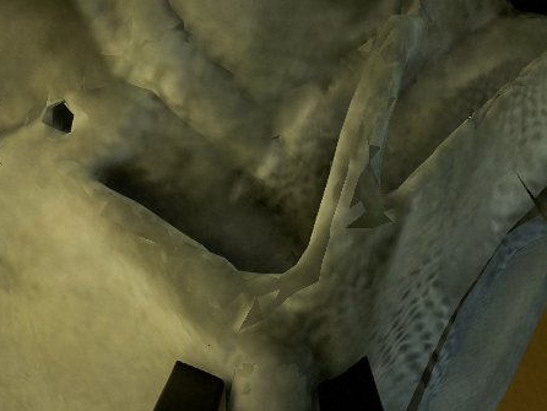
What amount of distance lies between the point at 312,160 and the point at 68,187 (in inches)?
1.36

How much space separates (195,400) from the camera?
7.7 cm

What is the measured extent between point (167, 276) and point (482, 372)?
0.10 metres

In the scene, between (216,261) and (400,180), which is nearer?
(216,261)

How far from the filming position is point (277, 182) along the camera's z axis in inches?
4.22

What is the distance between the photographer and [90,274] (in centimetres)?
9.9

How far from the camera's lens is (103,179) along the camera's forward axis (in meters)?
0.10

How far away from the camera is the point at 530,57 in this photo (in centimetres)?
11.7

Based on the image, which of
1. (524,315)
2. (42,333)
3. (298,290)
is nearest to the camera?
(298,290)

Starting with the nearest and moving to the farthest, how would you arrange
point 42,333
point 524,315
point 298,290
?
point 298,290, point 42,333, point 524,315

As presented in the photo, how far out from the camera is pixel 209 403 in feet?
0.25

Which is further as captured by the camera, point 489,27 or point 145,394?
point 489,27

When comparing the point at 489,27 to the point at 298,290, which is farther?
the point at 489,27

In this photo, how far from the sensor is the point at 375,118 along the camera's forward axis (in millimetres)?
93

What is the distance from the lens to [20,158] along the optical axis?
105 millimetres

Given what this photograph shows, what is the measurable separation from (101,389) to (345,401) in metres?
0.04

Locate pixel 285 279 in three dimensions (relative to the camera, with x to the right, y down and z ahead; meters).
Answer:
(0.001, 0.008, 0.083)

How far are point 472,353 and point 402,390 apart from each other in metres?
0.06

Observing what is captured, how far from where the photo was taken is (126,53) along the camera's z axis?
100 mm

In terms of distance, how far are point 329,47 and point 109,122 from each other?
3.3 centimetres

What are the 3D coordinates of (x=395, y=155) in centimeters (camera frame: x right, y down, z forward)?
(1.9, -0.8, 11.4)

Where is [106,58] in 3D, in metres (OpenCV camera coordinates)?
(-0.023, -0.020, 0.100)
